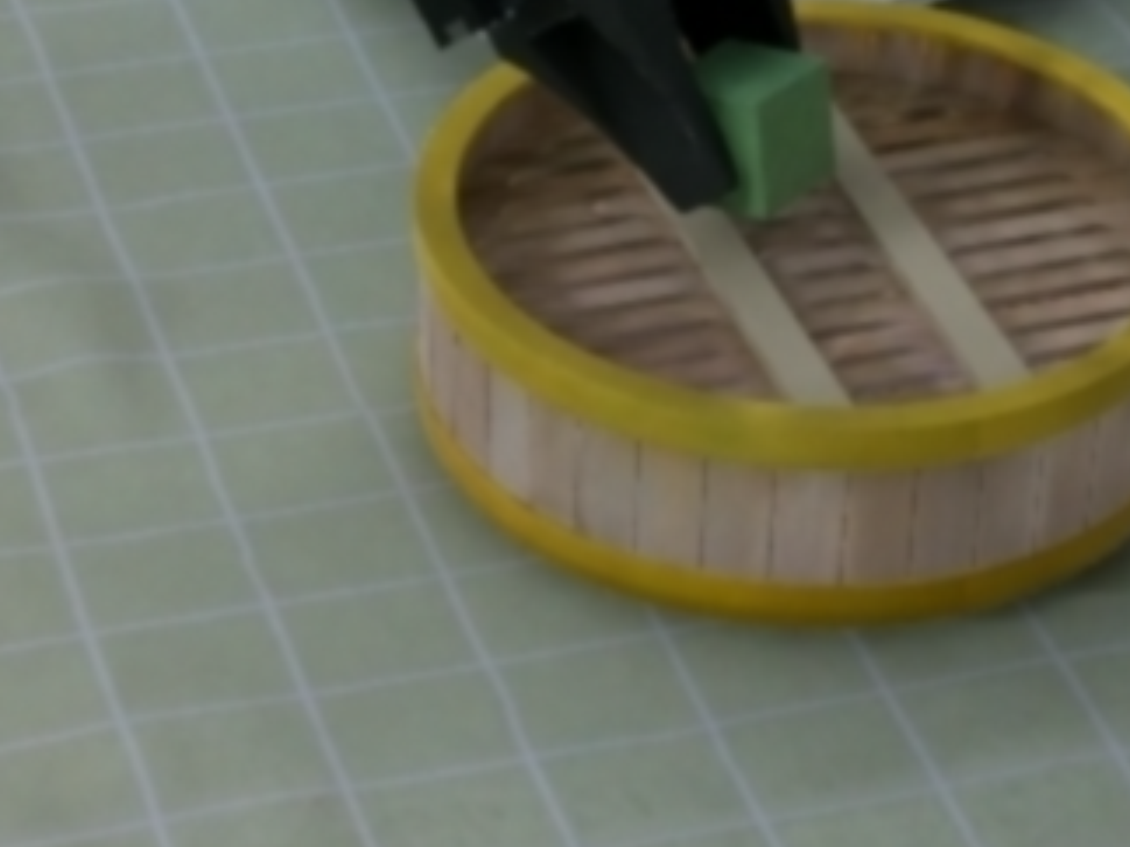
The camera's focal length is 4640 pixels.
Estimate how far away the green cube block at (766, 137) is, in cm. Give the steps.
Physical size ≈ 4.8 cm
Endpoints: (757, 45), (774, 213)
Size in pixels = √((774 − 757)² + (213 − 45)²) = 169 px
Distance = focal length × physical size / size in pixels = 4640 × 4.8 / 169 = 131.8 cm
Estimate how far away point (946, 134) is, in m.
1.338
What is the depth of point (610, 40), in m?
1.252
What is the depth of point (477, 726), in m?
1.162
